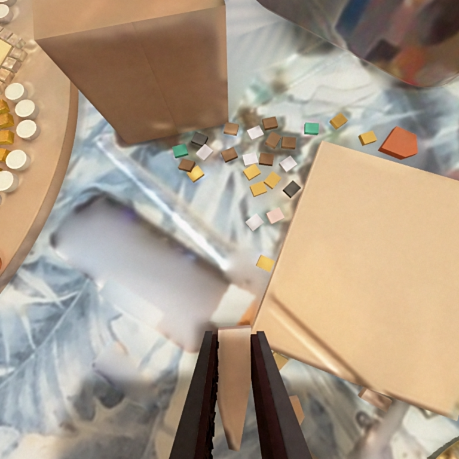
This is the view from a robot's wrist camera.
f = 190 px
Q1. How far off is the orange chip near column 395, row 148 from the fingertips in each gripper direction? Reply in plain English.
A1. 12.6 centimetres to the right, 11.7 centimetres up and 6.4 centimetres forward in the gripper frame.

